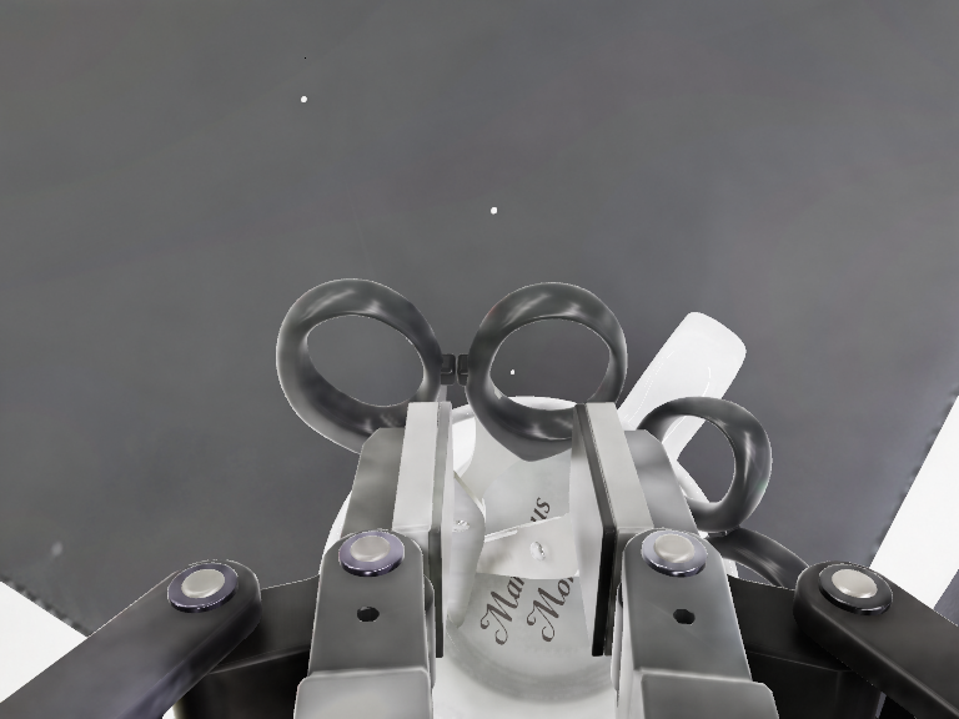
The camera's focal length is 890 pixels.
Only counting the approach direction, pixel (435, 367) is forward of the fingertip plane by 1.4 cm.
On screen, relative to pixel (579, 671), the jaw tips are higher.
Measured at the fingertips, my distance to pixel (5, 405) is 23.4 cm.
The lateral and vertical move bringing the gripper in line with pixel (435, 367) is 1.3 cm left and 0.9 cm up.
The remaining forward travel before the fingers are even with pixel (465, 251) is 15.6 cm.
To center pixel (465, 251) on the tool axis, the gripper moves 1.0 cm left and 1.6 cm down.
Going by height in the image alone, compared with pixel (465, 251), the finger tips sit lower.
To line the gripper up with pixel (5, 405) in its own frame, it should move 17.1 cm left and 6.9 cm down.
